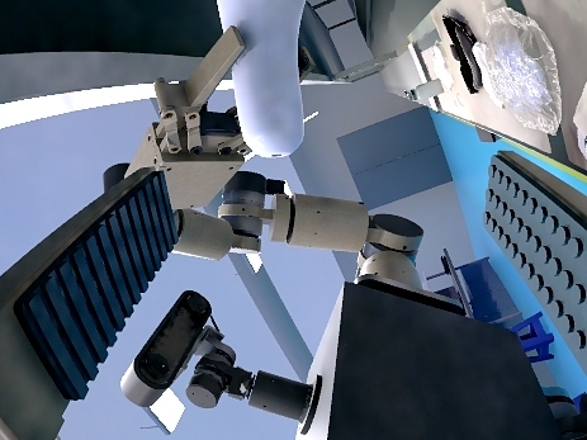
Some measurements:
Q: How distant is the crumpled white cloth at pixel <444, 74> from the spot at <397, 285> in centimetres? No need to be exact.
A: 88
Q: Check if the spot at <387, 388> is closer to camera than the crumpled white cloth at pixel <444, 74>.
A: Yep.
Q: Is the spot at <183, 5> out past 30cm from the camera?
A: Yep.
